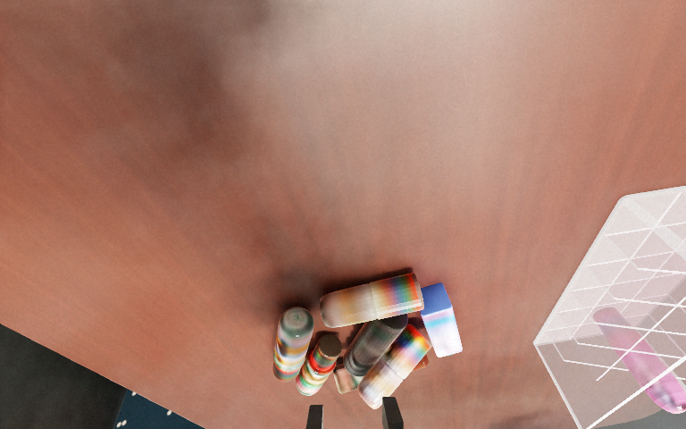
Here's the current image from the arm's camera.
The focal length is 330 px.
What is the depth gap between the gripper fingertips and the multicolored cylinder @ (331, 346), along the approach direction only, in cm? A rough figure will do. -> Close to 5 centimetres.
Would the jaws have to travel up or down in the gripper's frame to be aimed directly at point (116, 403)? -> To aim directly at point (116, 403), the end effector must shift, in its own frame, down.
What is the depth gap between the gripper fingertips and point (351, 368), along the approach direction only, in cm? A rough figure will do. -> Close to 6 centimetres.
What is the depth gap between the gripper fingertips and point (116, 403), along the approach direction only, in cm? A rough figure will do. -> Close to 10 centimetres.
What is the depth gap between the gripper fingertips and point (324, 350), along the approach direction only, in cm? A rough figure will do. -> Close to 5 centimetres.
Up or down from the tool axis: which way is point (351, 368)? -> In the gripper's own frame, the vertical direction toward point (351, 368) is down.
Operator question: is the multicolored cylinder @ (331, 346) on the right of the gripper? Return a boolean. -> false
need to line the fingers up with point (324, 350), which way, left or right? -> From what I can see, left.
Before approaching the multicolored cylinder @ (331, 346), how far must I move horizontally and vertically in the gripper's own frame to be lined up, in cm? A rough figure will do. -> You'd move 1 centimetre to the left and 1 centimetre up.
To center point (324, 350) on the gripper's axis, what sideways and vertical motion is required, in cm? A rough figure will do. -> Aligning the claw with point (324, 350) in gripper coordinates takes 2 centimetres to the left and 1 centimetre up.
